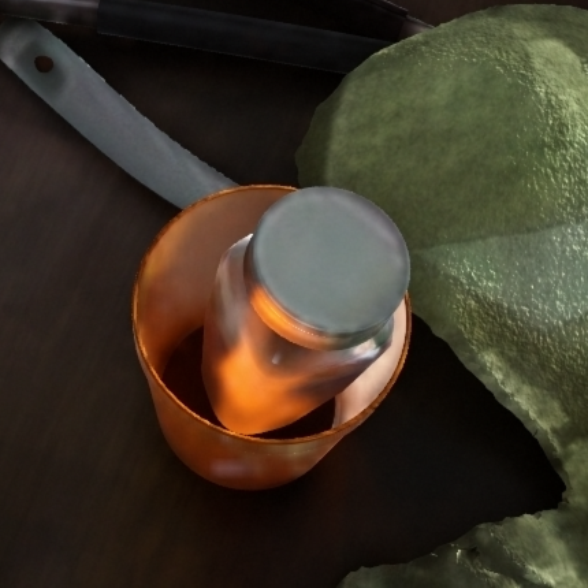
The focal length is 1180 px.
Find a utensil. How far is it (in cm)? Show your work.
Pixel: (93, 108)
Endpoints: (90, 143), (125, 99)
Size in the image = √((125 - 90)² + (143 - 99)²) = 56 px
Actual size ≈ 2.1 cm
Distance from the camera = focal length × actual size / size in the image = 1180 × 2.1 / 56 = 44.2 cm
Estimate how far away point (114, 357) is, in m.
0.409
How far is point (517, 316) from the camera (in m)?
0.374
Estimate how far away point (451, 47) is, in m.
0.381
